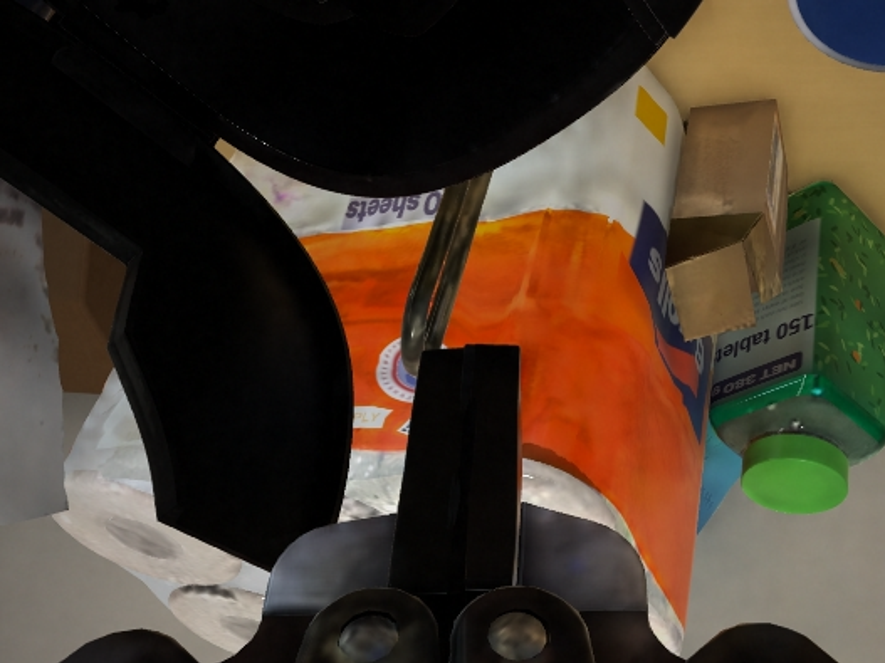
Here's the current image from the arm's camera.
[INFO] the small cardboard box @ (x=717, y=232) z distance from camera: 22.1 inches
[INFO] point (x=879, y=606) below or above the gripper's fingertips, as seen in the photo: Below
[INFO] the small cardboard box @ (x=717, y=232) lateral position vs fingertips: Right by 4.0 inches
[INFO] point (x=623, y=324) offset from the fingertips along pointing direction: 12.5 inches
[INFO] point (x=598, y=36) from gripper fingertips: 5.9 inches
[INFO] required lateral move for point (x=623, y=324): Right
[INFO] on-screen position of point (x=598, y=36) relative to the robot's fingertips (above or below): Above
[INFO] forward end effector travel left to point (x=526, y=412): 10.1 inches
